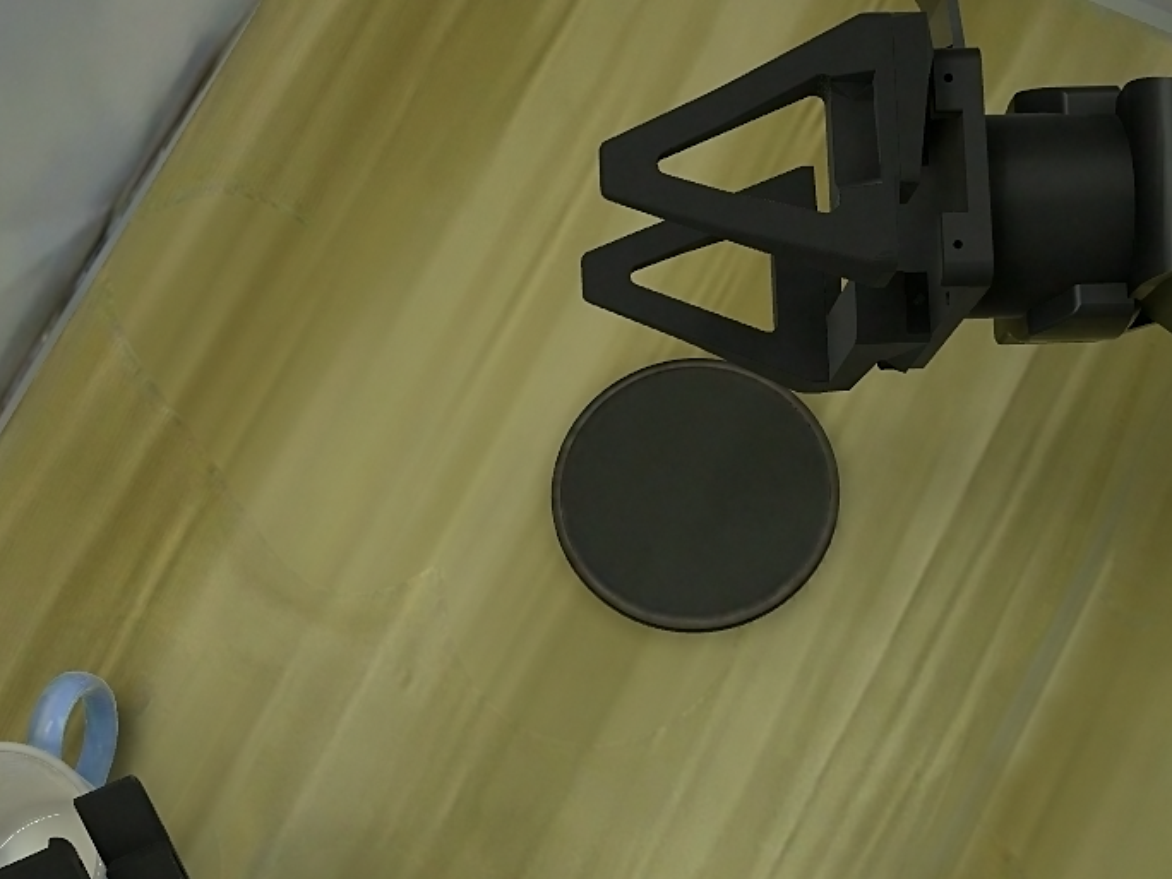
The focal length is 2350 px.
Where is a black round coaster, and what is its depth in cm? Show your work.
Position in the image: (729, 521)
Edge pixels: (567, 433), (822, 560)
Size in pixels = sqrt((822 - 567)^2 + (560 - 433)^2) = 285 px
Actual size ≈ 11.0 cm
Depth = focal length * actual size / size in pixels = 2350 * 11.0 / 285 = 90.7 cm
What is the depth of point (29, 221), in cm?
92.3
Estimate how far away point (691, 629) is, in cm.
88.4
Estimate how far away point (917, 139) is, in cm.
59.2
